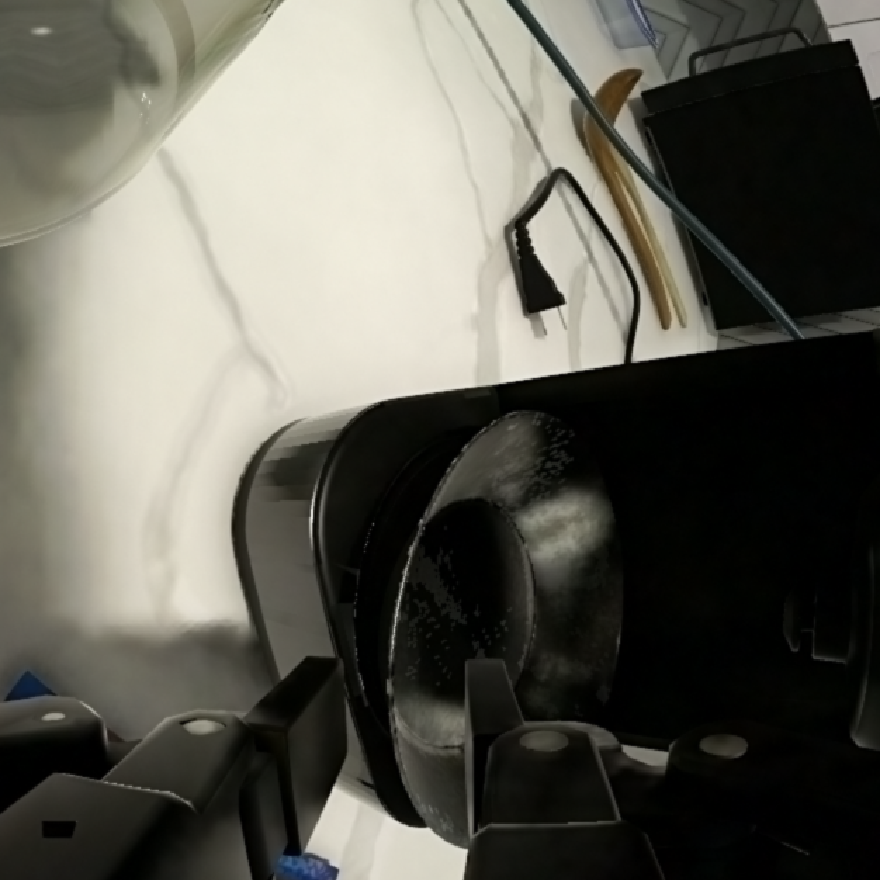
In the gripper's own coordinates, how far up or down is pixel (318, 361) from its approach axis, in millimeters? up by 89
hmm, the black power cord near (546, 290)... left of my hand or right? right
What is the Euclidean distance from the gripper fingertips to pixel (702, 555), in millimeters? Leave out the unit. 136
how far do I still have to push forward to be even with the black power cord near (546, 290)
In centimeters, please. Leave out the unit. 18.2
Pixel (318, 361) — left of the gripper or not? Yes
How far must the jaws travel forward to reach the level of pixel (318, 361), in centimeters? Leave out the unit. 8.4
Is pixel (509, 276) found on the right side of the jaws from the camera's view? Yes
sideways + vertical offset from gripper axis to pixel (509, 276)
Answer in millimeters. right by 43, up by 168
